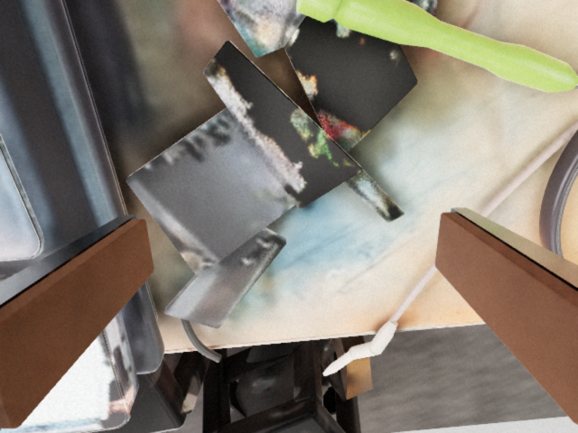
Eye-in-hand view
Of point x=130, y=303 and the white cable at x=369, y=351, the camera is closer to point x=130, y=303.
Of point x=4, y=274 and point x=542, y=368, the camera is closer to point x=542, y=368.
The green screwdriver at x=499, y=56 sits 4.6 in from the camera.
Looking through the camera, point x=278, y=139 is about 4.9 in away.
Seen from the camera, point x=331, y=142 lies at a depth of 4.9 in.
The z-distance from the camera to point x=9, y=233 is 4.5 in.
From point x=9, y=233 to the green screwdriver at x=499, y=56 it is 7.2 in.
